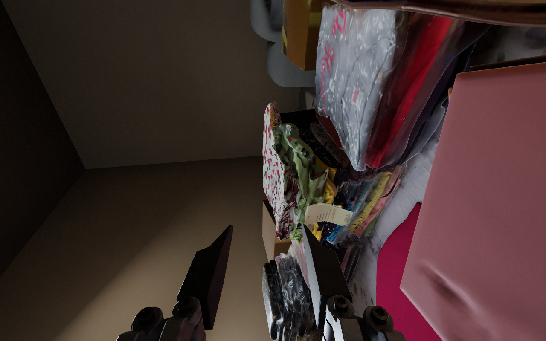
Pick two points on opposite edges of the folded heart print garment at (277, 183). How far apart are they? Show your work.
Actual size ≈ 36.0 cm
Opposite edges: (272, 101), (282, 240)
Size in the image = √((282 − 272)² + (240 − 101)²) = 139 px
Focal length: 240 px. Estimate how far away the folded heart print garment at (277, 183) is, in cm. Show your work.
Distance from the camera = focal length × actual size ÷ size in the image = 240 × 36.0 ÷ 139 = 62.2 cm
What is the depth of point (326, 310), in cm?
8.9
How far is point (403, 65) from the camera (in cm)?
30.3
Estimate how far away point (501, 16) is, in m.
0.109
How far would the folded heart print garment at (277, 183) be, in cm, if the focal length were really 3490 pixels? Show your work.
Distance from the camera = focal length × actual size ÷ size in the image = 3490 × 36.0 ÷ 139 = 903.9 cm
